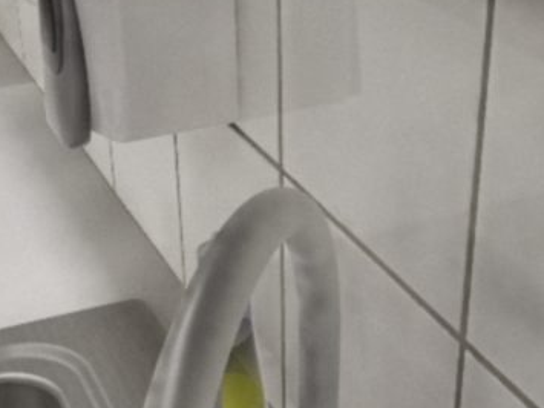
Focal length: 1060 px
The camera is separated from the spot at pixel (x=98, y=327) by 0.858 meters.
Of the two, the spot at pixel (x=78, y=184) and the spot at pixel (x=111, y=382), the farther is the spot at pixel (x=78, y=184).
From the camera's viewpoint, the farther of the spot at pixel (x=137, y=398) and the spot at pixel (x=480, y=224) is the spot at pixel (x=137, y=398).
The spot at pixel (x=474, y=221) sits 0.463 meters from the camera.
Seen from the camera, the spot at pixel (x=521, y=252) lies at a depth of 0.432 meters.
